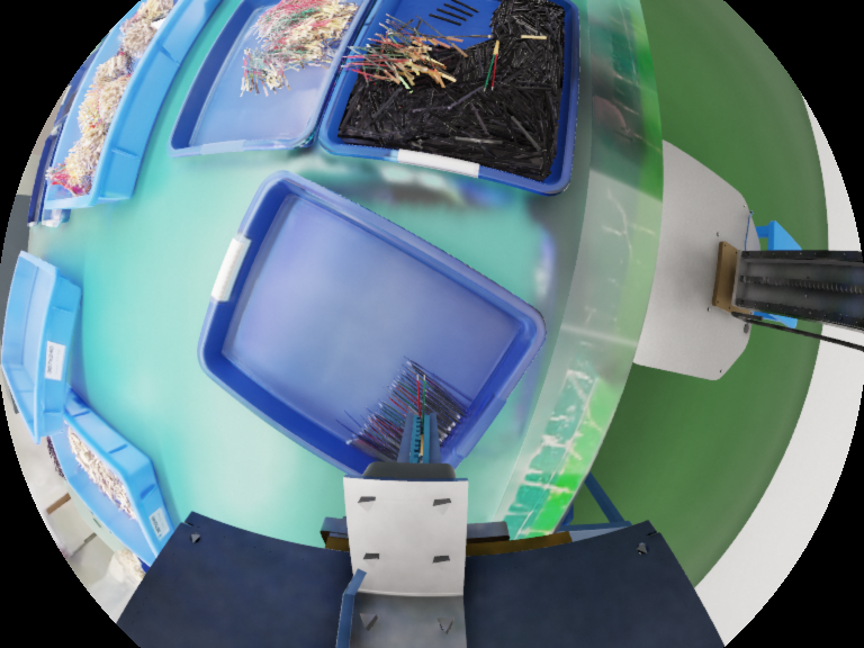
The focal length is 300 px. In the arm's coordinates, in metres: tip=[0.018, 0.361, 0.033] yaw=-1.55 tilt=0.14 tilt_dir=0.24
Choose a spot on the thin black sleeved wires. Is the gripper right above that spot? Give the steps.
Thin black sleeved wires: at (441, 395)
Spot straight below the gripper: (425, 399)
Gap right in the picture ~ 0.011 m
Gap up in the picture ~ 0.004 m
Picture right, in the arm's axes = (cos(yaw), sin(yaw)) = (cos(-1.55), sin(-1.55)) = (0.021, -1.000)
Picture up, in the arm's axes = (-sin(yaw), cos(yaw)) = (1.000, 0.021)
Move = gap right * picture right + gap up * picture up = 0.011 * (0.021, -1.000) + 0.004 * (1.000, 0.021) = (0.004, -0.011) m
Goal = tip + move = (0.018, 0.361) + (0.004, -0.011) = (0.022, 0.350) m
Distance to move = sqrt(0.004**2 + (-0.011)**2) = 0.012 m
Lined up (within 0.02 m)? 0.012 < 0.02, so yes
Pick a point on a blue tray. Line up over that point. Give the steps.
Blue tray: at (286, 279)
Spot straight below the gripper: (425, 399)
Gap right in the picture ~ -0.101 m
Gap up in the picture ~ 0.085 m
Picture right, in the arm's axes = (cos(yaw), sin(yaw)) = (cos(-1.55), sin(-1.55)) = (0.021, -1.000)
Picture up, in the arm's axes = (-sin(yaw), cos(yaw)) = (1.000, 0.021)
Move = gap right * picture right + gap up * picture up = -0.101 * (0.021, -1.000) + 0.085 * (1.000, 0.021) = (0.083, 0.103) m
Goal = tip + move = (0.018, 0.361) + (0.083, 0.103) = (0.101, 0.464) m
Distance to move = sqrt(0.083**2 + 0.103**2) = 0.132 m
Lined up before the move (within 0.02 m)? 0.132 >= 0.02, so no
